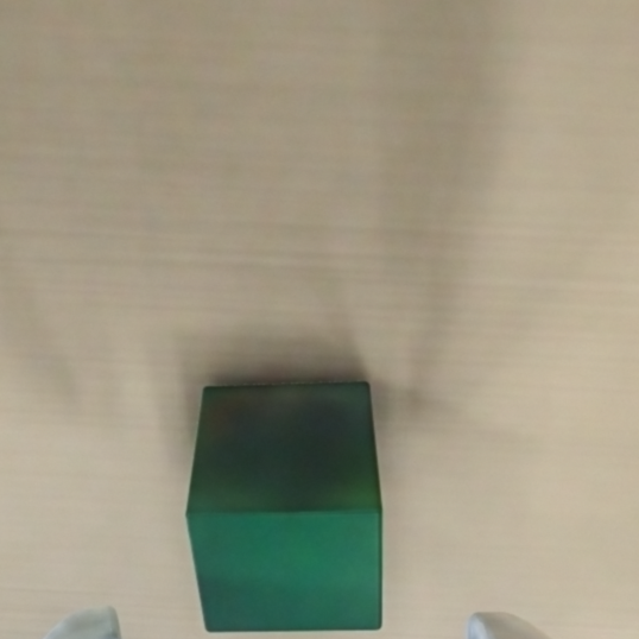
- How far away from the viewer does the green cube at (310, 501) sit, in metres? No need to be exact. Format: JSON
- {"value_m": 0.09}
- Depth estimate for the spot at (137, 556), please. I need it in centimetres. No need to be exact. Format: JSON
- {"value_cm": 13}
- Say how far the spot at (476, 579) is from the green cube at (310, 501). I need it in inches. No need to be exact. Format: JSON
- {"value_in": 2}
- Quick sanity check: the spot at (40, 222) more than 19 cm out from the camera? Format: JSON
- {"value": false}
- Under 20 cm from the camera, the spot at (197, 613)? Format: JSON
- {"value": true}
